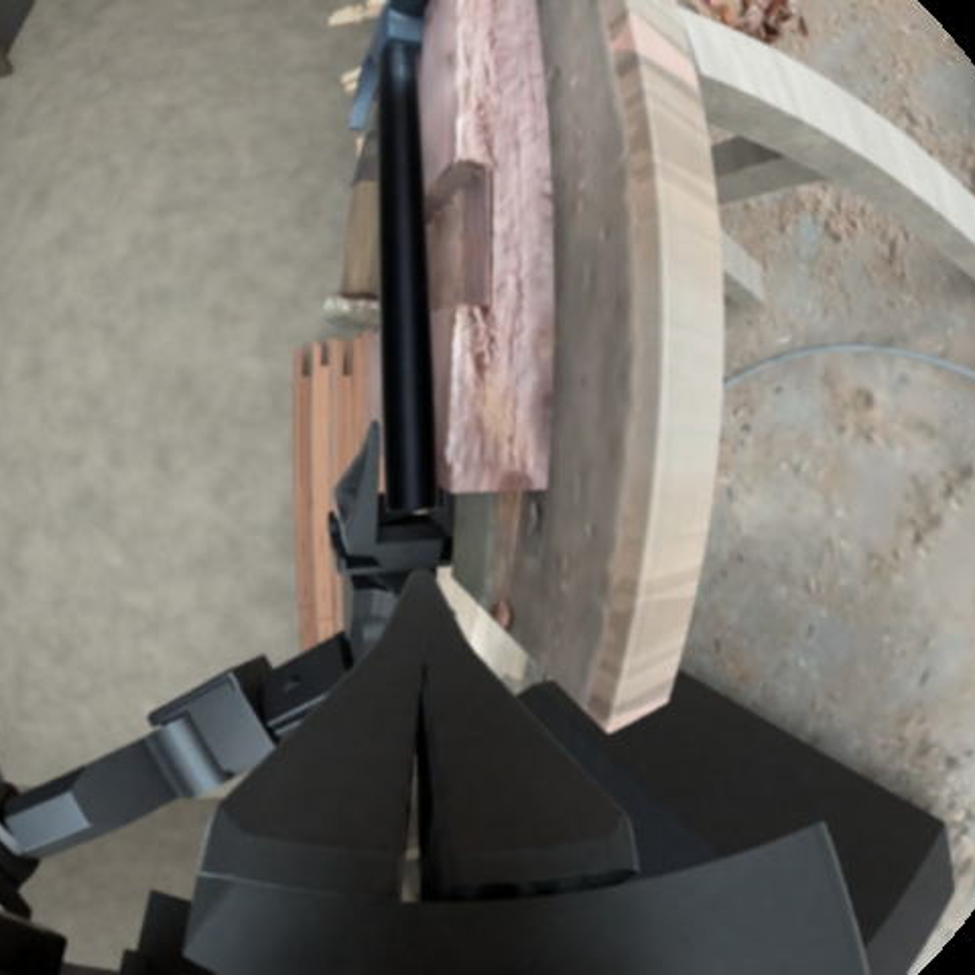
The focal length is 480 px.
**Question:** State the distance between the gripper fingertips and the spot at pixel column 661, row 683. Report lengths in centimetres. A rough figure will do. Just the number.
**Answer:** 13

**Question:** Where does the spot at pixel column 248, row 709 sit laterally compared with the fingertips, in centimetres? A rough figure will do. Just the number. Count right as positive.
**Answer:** -17

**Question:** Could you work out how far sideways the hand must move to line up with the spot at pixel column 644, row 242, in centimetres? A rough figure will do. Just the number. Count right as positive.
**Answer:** +7

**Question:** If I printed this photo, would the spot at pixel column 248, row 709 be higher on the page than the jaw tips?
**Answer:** no

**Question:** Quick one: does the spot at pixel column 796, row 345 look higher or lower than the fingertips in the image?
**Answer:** higher

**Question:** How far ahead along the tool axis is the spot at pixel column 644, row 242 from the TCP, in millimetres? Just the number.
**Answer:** 80

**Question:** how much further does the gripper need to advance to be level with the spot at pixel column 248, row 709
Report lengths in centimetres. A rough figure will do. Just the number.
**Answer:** 15

